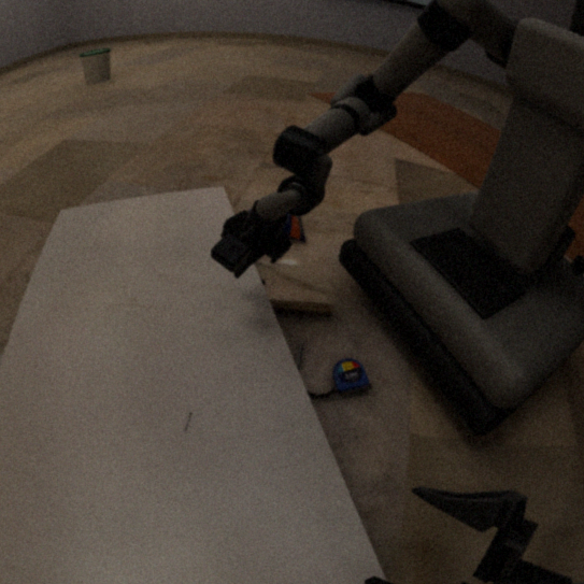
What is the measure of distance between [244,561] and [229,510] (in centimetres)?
6.7

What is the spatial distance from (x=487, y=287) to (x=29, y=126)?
2.24 metres

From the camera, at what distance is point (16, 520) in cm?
28.6

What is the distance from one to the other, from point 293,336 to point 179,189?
638mm

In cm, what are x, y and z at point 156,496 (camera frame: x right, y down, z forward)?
(-16.0, 25.1, 36.0)

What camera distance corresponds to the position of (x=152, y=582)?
0.28 m

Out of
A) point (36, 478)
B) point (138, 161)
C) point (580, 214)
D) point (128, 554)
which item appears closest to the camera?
point (128, 554)

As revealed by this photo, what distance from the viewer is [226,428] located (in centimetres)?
44.7

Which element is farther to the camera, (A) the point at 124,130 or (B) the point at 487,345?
(A) the point at 124,130

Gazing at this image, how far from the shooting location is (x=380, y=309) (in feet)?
2.24

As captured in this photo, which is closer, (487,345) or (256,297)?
(487,345)

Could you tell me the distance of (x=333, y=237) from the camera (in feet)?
3.09

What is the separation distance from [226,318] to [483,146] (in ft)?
6.14

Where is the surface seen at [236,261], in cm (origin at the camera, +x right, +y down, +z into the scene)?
(-7.6, -4.1, 47.6)

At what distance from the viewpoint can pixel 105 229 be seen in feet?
2.65

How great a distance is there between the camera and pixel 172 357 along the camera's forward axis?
0.53 meters

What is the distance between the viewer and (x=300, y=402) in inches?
19.29
